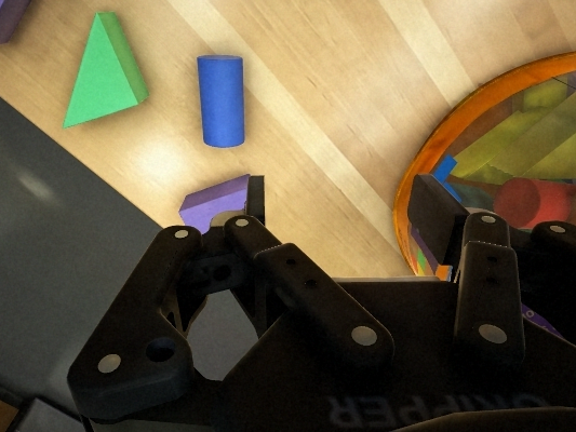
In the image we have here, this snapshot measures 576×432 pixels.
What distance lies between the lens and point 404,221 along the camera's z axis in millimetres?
400

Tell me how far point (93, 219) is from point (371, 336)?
171.1 centimetres

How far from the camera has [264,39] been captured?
13.07 inches

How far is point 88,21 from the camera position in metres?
0.318

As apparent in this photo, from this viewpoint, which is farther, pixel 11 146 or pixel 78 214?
pixel 78 214

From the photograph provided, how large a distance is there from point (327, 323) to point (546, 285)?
8.5 cm

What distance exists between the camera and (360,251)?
44.8cm

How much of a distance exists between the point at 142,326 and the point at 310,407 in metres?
0.039

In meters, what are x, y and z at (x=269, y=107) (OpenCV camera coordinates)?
(-0.018, -0.105, 0.361)

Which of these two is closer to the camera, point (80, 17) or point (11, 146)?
point (80, 17)

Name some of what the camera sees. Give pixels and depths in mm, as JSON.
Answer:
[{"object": "green triangle", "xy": [101, 65], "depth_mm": 301}, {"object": "blue cylinder", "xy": [223, 122], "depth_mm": 327}]

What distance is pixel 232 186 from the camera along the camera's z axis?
1.239ft

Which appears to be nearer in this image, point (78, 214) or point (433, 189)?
point (433, 189)

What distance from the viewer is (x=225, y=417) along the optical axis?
67 millimetres

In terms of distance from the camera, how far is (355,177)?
401 mm

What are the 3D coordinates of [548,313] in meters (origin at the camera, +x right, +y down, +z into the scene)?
(0.080, 0.030, 0.119)

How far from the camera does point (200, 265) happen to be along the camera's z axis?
0.370 ft

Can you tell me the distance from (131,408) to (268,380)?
2.7 centimetres
